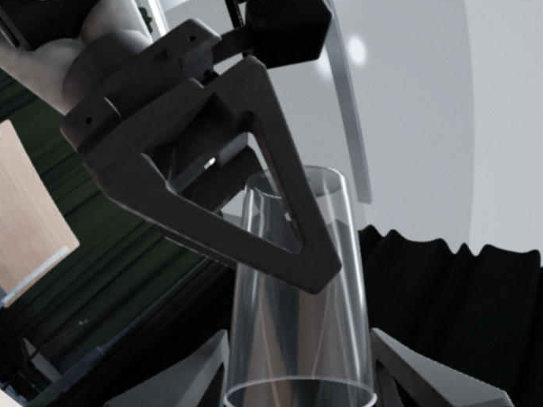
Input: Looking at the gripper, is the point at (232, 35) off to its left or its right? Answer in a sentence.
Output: The lateral correction needed for the point at (232, 35) is to the left.
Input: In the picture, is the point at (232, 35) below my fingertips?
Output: No.
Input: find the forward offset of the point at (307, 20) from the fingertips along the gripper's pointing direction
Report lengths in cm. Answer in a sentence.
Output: For the fingertips to be even with the point at (307, 20), the arm must advance 5.8 cm.
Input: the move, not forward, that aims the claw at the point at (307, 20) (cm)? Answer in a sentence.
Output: The end effector points straight at the point at (307, 20) after shifting 0.5 cm to the right and 14.1 cm up.
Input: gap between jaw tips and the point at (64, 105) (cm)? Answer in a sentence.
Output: The point at (64, 105) is located 15.9 cm from the end effector's fingertips.
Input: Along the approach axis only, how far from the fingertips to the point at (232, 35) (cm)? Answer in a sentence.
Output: Moving straight along its axis, the tool tip reaches the level of the point at (232, 35) after 6.4 cm.
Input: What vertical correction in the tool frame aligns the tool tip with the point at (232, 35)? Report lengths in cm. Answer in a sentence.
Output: The gripper's vertical error to the point at (232, 35), expressed in its own frame, is 13.4 cm up.
